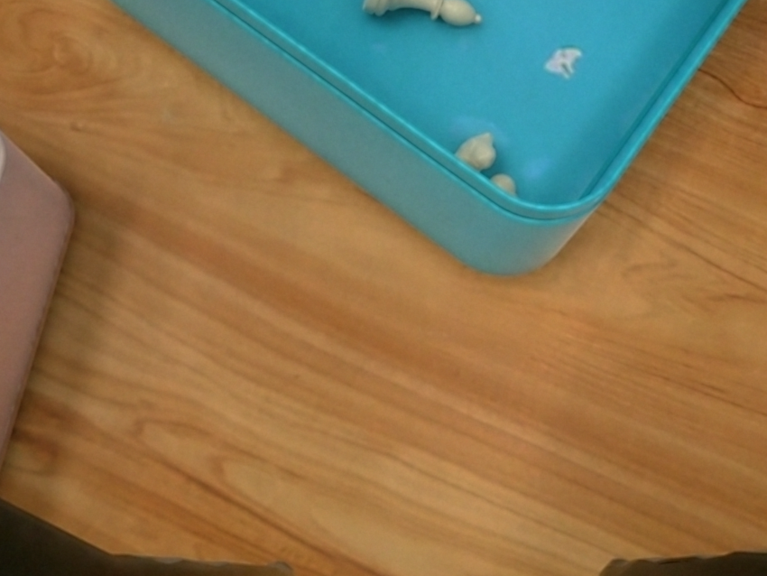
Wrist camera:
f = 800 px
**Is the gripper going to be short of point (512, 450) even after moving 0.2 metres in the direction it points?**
No.

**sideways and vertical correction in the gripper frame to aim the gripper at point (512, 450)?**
0.031 metres to the right; 0.073 metres down.

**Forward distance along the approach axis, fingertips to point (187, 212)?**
Around 0.166 metres.

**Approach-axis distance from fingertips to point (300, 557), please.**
Around 0.113 metres.

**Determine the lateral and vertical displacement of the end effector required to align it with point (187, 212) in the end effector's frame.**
0.065 metres to the left; 0.014 metres down.

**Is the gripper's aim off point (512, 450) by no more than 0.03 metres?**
No.

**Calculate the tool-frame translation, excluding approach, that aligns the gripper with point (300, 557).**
0.028 metres to the left; 0.094 metres down.

